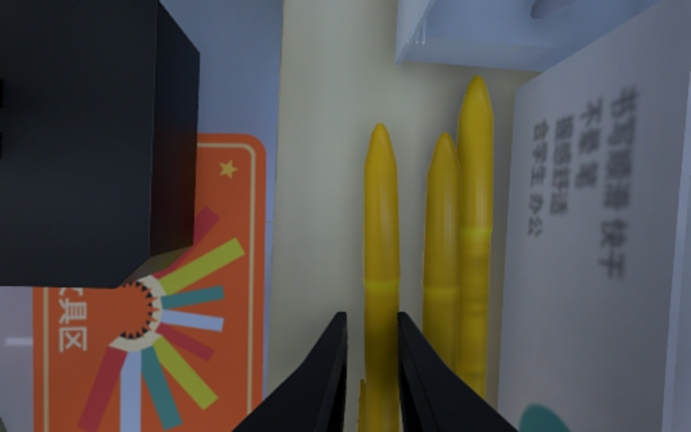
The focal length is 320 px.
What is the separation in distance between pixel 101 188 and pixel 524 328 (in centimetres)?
71.4

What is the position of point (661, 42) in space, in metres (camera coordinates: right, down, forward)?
(0.064, -0.035, 0.064)

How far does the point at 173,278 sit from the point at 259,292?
0.749ft

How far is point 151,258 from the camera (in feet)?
2.045

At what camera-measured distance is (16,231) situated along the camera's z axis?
586mm

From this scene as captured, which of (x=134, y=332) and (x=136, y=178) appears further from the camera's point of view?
(x=134, y=332)

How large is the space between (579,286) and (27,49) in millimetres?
870

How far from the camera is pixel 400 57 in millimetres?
104

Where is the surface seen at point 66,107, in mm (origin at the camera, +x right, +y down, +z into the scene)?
(-511, -199, 588)

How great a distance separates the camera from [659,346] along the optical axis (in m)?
0.062

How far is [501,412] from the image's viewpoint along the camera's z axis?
114 millimetres

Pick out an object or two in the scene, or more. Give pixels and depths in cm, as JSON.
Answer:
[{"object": "yellow pen", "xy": [377, 338], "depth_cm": 10.2}]

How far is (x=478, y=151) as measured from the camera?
0.337 ft

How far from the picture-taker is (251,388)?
0.870 metres

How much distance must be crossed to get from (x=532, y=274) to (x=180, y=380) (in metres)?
0.998

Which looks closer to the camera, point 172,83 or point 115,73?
point 115,73

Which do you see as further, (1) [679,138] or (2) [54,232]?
(2) [54,232]

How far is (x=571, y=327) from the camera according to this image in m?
0.084
